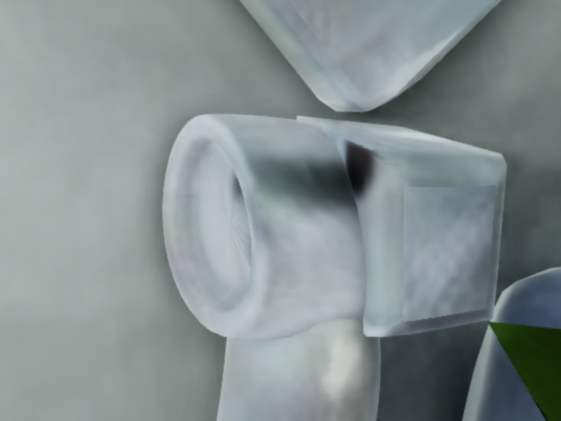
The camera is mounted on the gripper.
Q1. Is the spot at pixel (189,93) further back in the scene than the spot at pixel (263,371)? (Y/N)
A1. Y

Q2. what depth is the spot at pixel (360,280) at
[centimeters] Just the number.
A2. 12.8

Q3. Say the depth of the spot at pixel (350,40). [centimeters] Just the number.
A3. 14.8

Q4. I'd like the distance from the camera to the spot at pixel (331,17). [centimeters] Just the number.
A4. 14.5

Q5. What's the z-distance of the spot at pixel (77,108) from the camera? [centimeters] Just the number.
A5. 14.6

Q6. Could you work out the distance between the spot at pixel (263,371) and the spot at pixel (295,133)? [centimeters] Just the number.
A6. 5.3

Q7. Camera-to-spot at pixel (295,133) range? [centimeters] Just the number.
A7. 13.9

